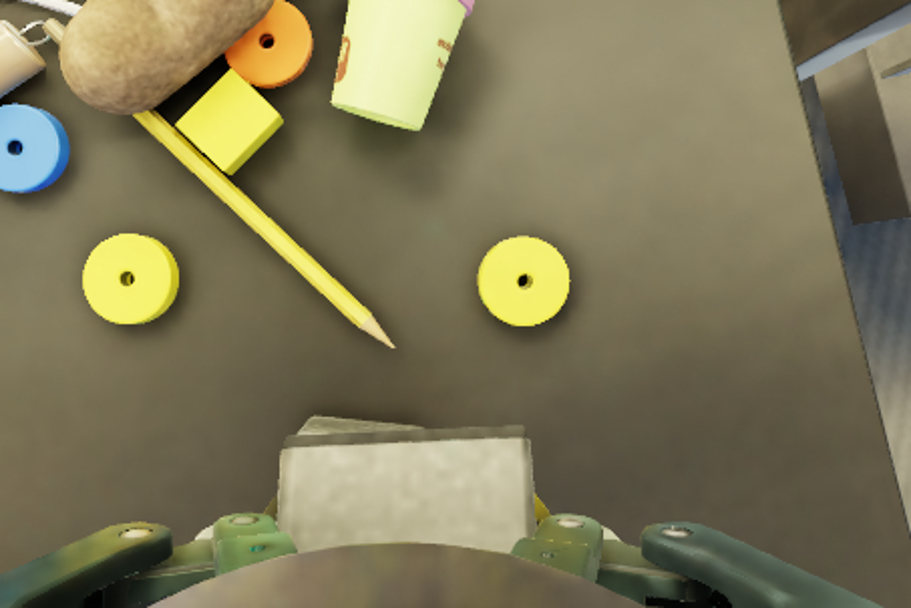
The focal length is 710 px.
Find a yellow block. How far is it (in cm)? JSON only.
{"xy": [232, 139], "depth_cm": 28.2}
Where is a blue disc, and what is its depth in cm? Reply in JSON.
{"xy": [31, 127], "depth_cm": 28.8}
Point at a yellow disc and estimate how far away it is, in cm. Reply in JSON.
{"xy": [513, 300], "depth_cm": 28.6}
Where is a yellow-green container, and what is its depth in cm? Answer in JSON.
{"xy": [379, 43], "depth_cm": 25.9}
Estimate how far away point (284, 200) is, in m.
0.30
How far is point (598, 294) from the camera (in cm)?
29.6
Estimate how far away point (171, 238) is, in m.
0.30
